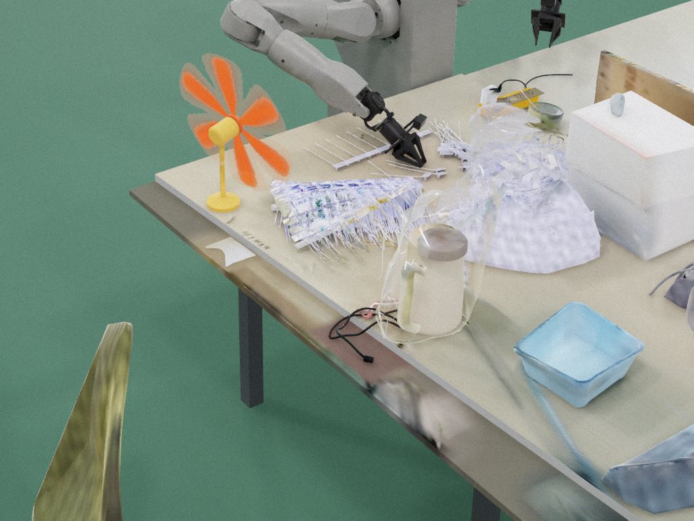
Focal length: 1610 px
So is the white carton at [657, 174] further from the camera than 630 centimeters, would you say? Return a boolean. false
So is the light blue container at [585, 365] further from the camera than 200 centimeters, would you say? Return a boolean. true
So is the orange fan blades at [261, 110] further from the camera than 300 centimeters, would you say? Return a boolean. true
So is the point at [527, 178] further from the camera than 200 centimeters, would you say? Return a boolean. true
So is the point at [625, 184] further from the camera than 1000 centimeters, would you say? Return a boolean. false
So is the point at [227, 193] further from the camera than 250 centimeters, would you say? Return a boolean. true
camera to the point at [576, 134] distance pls roughly 419 centimeters
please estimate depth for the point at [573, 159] roughly 423 centimeters
